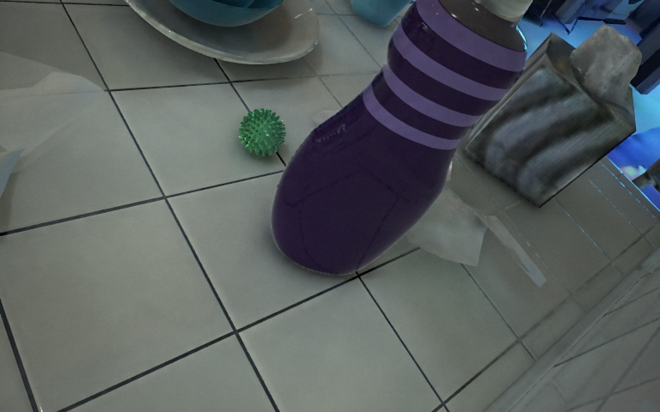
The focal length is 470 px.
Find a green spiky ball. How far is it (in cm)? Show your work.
Position in the image: (269, 132)
Edge pixels: (256, 155), (267, 109)
Size in the image = sqrt((267 - 256)**2 + (155 - 109)**2) = 47 px
Actual size ~ 4.0 cm
Distance from the camera = focal length * actual size / size in the image = 470 * 4.0 / 47 = 40.0 cm
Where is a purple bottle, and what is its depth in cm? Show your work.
Position in the image: (337, 178)
Edge pixels: (356, 96), (448, 169)
Size in the image = sqrt((448 - 356)**2 + (169 - 96)**2) = 117 px
Actual size ~ 7.1 cm
Distance from the camera = focal length * actual size / size in the image = 470 * 7.1 / 117 = 28.5 cm
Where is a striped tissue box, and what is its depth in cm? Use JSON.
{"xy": [526, 154], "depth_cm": 51.2}
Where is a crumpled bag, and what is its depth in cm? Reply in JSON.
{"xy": [460, 223], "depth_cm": 39.6}
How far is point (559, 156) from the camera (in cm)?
49.8
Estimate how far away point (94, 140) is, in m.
0.341
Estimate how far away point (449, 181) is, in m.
0.501
